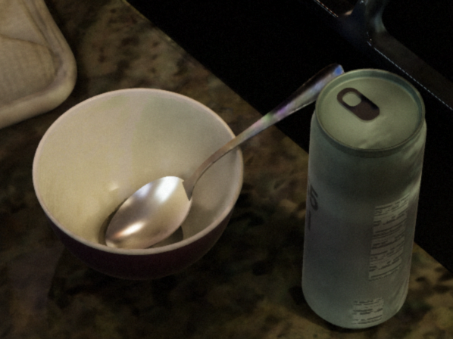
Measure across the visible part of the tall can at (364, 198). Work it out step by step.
Real size ≈ 5.6 cm
Opposite edges: (306, 194), (417, 202)
Apparent size = √((417 − 306)² + (202 − 194)²) = 111 px
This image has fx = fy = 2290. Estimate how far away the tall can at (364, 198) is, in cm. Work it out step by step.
Distance = focal length × real size / apparent size = 2290 × 5.6 / 111 = 115.5 cm
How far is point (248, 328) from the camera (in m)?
1.244
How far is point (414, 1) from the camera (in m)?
1.373
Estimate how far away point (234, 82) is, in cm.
134.2
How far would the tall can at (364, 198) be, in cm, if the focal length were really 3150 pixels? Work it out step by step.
Distance = focal length × real size / apparent size = 3150 × 5.6 / 111 = 158.9 cm
